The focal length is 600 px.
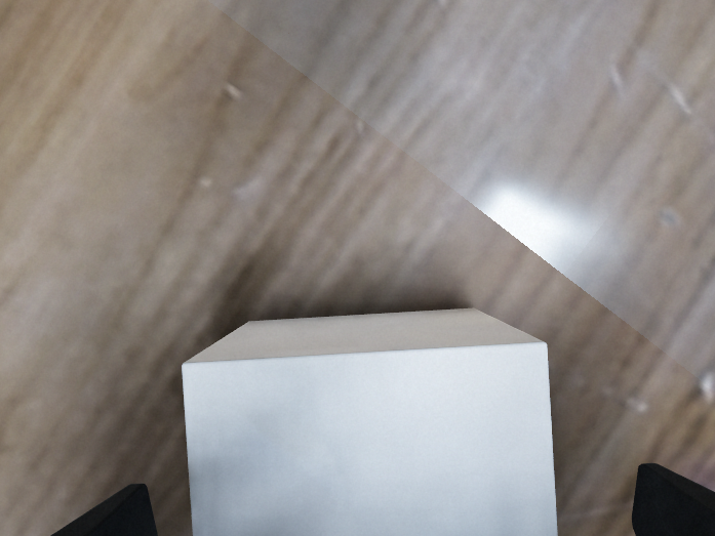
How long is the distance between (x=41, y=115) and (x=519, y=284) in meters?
0.119

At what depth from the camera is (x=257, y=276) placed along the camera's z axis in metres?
0.140

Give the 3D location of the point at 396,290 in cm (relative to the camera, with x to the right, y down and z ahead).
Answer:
(0.9, 0.5, 14.0)

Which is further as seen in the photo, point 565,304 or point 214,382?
point 565,304

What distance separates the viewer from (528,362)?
0.087 meters

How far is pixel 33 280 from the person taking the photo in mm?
140

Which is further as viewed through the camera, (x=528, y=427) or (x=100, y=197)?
(x=100, y=197)

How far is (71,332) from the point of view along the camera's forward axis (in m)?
0.140

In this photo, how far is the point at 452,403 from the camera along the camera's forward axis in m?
0.087

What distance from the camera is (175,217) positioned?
140mm

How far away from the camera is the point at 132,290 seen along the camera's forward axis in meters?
0.140

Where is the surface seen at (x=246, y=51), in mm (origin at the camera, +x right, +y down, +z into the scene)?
(-26, -50, 139)

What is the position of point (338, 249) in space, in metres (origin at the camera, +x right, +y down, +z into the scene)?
(-0.005, -0.004, 0.140)

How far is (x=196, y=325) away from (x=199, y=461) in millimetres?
57

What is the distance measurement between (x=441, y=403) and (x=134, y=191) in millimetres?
91

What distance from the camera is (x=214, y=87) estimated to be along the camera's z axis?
0.139 m

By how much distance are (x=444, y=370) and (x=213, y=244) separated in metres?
0.073

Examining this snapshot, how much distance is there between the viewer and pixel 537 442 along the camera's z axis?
8.7 cm

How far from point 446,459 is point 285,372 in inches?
1.04

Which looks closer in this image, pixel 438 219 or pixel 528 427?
pixel 528 427

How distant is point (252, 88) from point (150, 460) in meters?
0.091
